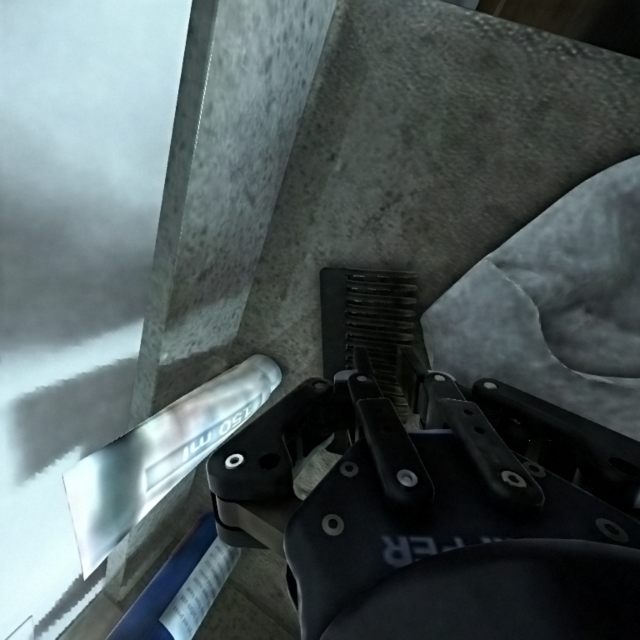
### Estimate the true distance between the white tube at (112, 486) and point (46, 72). Round it.
15 cm.

### The white tube at (112, 486) is how far from the camera? Round it.
12 cm.

### Estimate the distance from the camera to point (542, 16). Round it.
73 cm.

### How far is point (158, 512) from me, looking through this camera? Round it.
28 cm.

### Estimate how far from the lens point (46, 72) is. Round it.
8 cm.

### Point (374, 257) nearer to the lens than point (470, 358)? Reply YES or NO.
NO.

### How far is point (131, 129) to point (442, 209)? Round it.
15 cm.

### What is the depth value of point (131, 129)? Round it.
10 cm.

